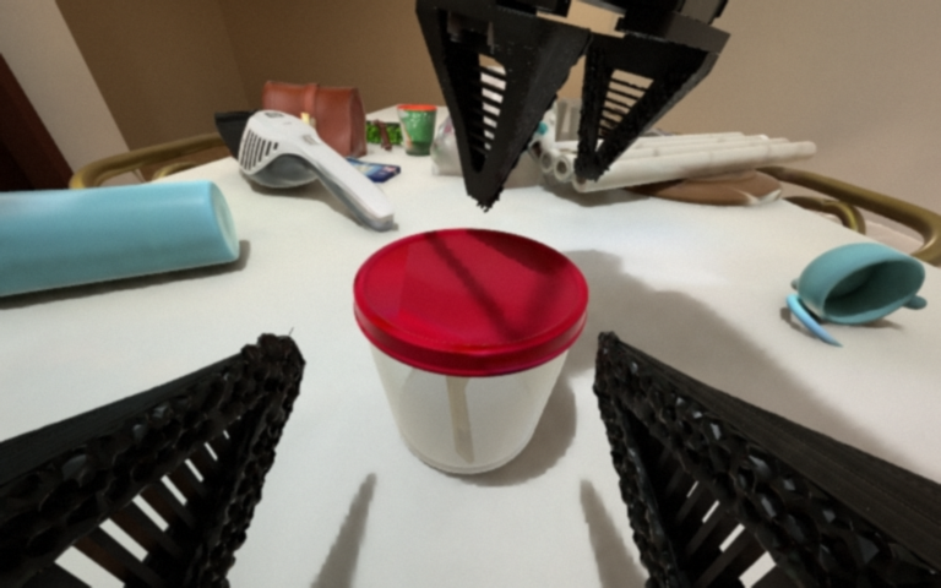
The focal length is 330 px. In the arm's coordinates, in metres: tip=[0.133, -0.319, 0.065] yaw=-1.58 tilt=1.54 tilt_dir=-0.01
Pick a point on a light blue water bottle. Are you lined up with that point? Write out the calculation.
Light blue water bottle: at (42, 245)
Where the gripper would land if lowered vertically: (446, 372)
Gap right in the picture ≈ -0.297 m
Gap up in the picture ≈ 0.139 m
Picture right, in the arm's axes = (cos(yaw), sin(yaw)) = (cos(-1.58), sin(-1.58)) = (-0.009, -1.000)
Picture up, in the arm's axes = (-sin(yaw), cos(yaw)) = (1.000, -0.009)
Move = gap right × picture right + gap up × picture up = -0.297 × (-0.009, -1.000) + 0.139 × (1.000, -0.009) = (0.142, 0.296) m
Goal = tip + move = (0.133, -0.319) + (0.142, 0.296) = (0.275, -0.023) m
Length of the move = √(0.142² + 0.296²) = 0.328 m
Lined up (within 0.02 m)? 0.328 ≥ 0.02, so no
